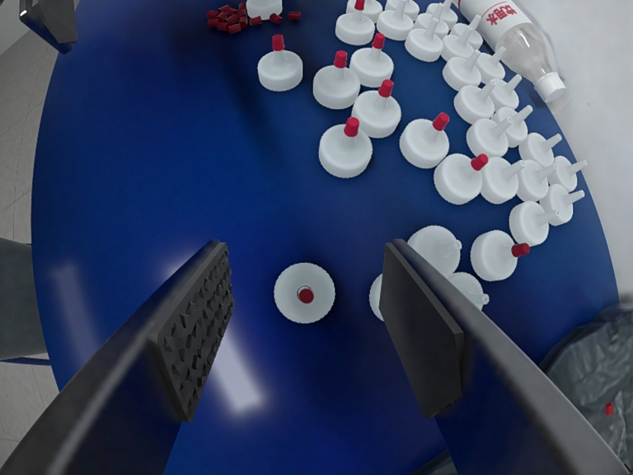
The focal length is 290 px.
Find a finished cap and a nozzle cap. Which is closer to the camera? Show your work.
Finished cap: pixel (335, 83), depth ~ 17.6 cm
Nozzle cap: pixel (288, 306), depth ~ 14.9 cm
Depths: 14.9 < 17.6
Closer: nozzle cap
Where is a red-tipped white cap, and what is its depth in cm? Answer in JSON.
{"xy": [452, 168], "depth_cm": 16.9}
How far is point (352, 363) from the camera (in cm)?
15.8
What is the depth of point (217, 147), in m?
0.181
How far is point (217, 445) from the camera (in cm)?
14.3
